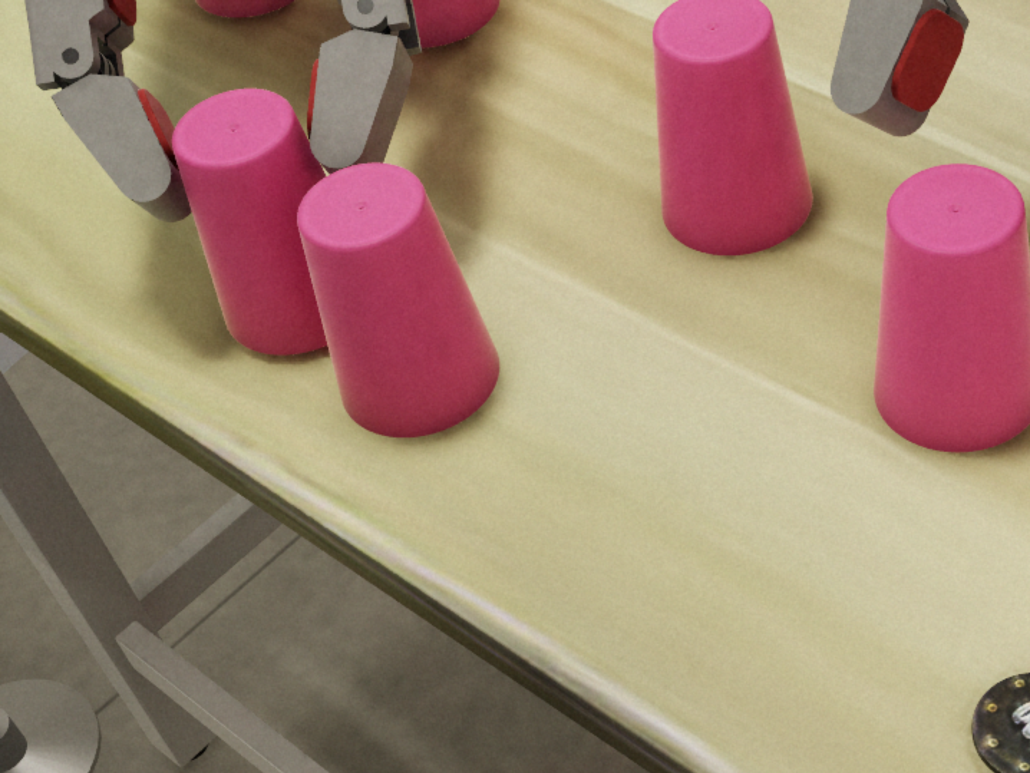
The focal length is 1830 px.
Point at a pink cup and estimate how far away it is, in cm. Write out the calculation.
Position in the image: (946, 306)
Endpoints: (958, 163), (958, 452)
Size in the image = 452 - 163 = 289 px
Physical size ~ 9.8 cm
Distance from the camera = focal length * physical size / size in the image = 1830 * 9.8 / 289 = 62.1 cm
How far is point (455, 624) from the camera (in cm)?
60.6
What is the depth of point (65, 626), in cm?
156.3
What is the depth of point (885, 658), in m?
0.570
